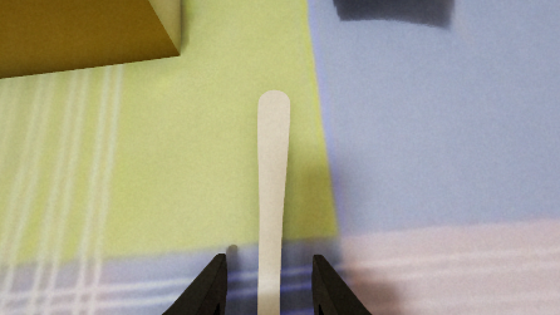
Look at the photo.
The range from the camera to the point at (258, 119) is 12.3 cm.
Relative to the camera, the point at (11, 50) sits at a depth of 11.6 cm.
The estimated distance from the point at (258, 119) to the point at (260, 296) is 6.7 cm.
